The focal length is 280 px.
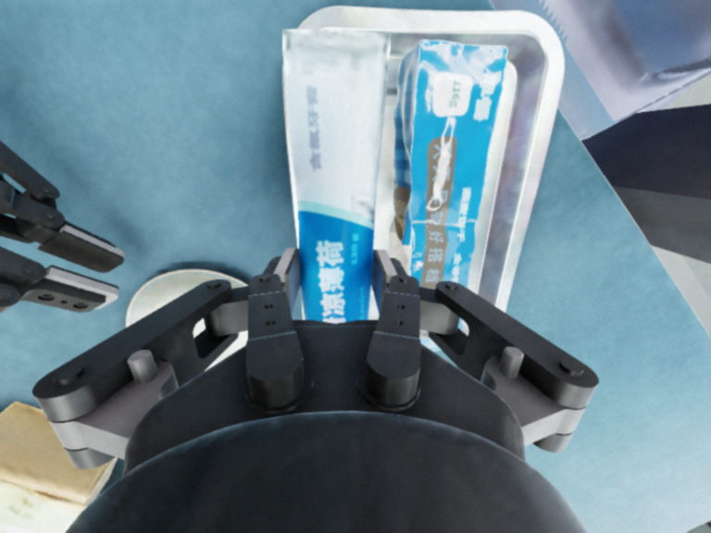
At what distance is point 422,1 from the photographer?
0.18 m

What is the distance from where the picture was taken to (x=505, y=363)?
7.9 cm

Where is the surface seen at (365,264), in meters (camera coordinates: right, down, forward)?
(0.005, -0.001, 0.151)

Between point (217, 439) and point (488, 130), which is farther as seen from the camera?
point (488, 130)

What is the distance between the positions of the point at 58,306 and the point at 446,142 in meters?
0.25

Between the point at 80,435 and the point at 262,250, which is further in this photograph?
the point at 262,250

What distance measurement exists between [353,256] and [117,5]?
0.696ft

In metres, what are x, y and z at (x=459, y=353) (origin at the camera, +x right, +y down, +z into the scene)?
(0.039, 0.033, 0.105)

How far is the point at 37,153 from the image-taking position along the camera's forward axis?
0.20 m

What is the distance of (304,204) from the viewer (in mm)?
142

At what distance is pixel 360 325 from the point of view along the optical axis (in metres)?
0.09

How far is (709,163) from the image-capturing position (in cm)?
32.0

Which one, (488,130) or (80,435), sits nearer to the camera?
(80,435)

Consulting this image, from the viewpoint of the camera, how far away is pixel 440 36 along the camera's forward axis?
17.2 cm

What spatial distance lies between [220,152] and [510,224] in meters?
0.23

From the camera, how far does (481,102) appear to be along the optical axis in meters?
0.16

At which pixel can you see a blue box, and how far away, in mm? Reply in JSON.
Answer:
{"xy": [454, 87], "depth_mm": 151}

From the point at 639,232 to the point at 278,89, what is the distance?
32.5 centimetres
